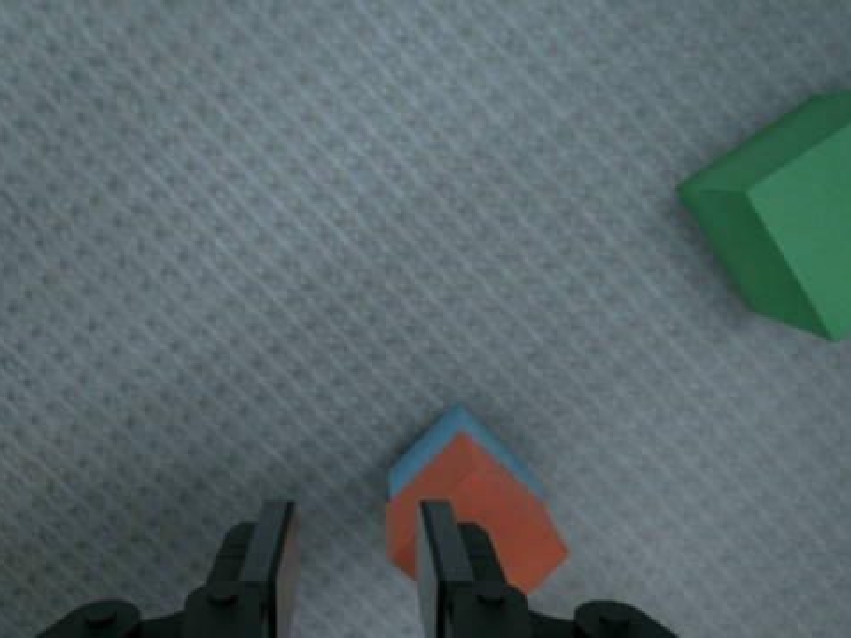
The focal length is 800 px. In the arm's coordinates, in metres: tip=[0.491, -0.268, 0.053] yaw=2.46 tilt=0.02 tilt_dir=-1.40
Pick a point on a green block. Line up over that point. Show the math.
Green block: at (768, 218)
Going straight down, the gripper lands at: (362, 401)
Gap right in the image: about 0.109 m
Gap up in the image: about 0.067 m
Image right, in the arm's axes = (cos(yaw), sin(yaw)) = (cos(2.46), sin(2.46)) = (-0.777, 0.630)
Image up, in the arm's axes = (-sin(yaw), cos(yaw)) = (-0.630, -0.777)
Move = gap right * image right + gap up * image up = 0.109 * (-0.777, 0.630) + 0.067 * (-0.630, -0.777) = (-0.127, 0.017) m
New position = tip + move = (0.491, -0.268) + (-0.127, 0.017) = (0.364, -0.251) m
Length of the move = sqrt((-0.127)^2 + 0.017^2) = 0.128 m
Lined up before moving (within 0.02 m)? 0.128 >= 0.02, so no
